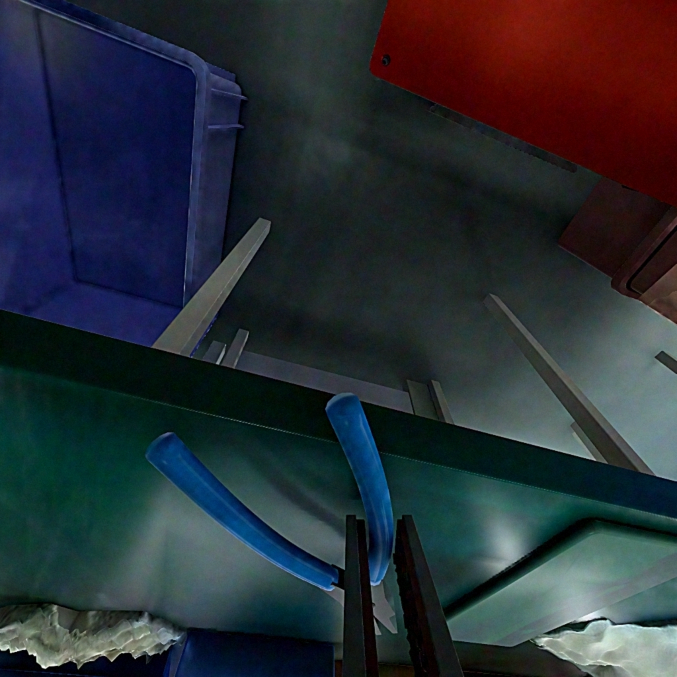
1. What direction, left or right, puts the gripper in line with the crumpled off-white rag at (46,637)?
Left
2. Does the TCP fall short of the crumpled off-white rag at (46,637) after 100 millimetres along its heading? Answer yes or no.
No
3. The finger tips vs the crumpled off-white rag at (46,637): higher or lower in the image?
Higher
